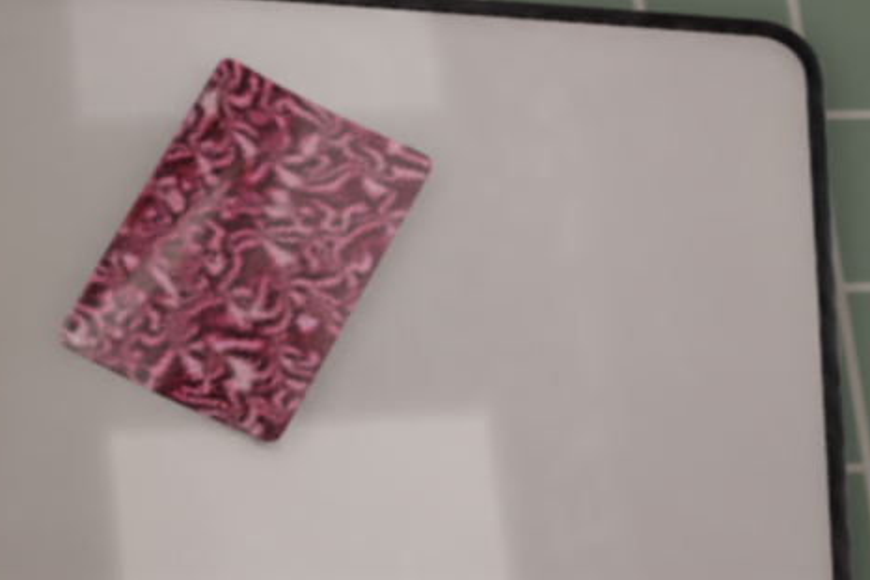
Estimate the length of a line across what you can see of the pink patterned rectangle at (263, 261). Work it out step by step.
Real size ≈ 5.6 cm
Endpoints: (140, 192), (351, 311)
Apparent size = √((351 − 140)² + (311 − 192)²) = 242 px
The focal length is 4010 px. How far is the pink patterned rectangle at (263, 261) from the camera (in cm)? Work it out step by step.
Depth = focal length × real size ÷ apparent size = 4010 × 5.6 ÷ 242 = 92.8 cm
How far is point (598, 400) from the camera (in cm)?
91.3
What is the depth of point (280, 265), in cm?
91.7
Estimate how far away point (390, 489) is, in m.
0.894
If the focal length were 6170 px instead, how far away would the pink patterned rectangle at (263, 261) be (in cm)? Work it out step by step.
Depth = focal length × real size ÷ apparent size = 6170 × 5.6 ÷ 242 = 142.8 cm
